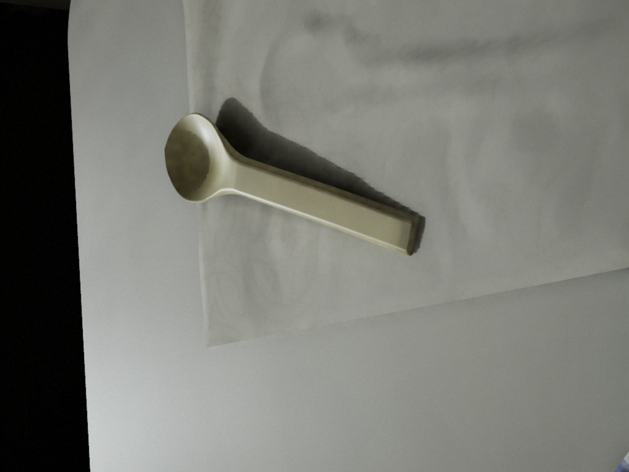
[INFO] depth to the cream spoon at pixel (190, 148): 0.314 metres.
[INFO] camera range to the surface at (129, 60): 0.394 metres.
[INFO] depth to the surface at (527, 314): 0.177 metres.
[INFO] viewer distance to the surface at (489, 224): 0.183 metres.
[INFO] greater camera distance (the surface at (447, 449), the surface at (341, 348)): The surface at (341, 348).
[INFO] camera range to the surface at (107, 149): 0.419 metres.
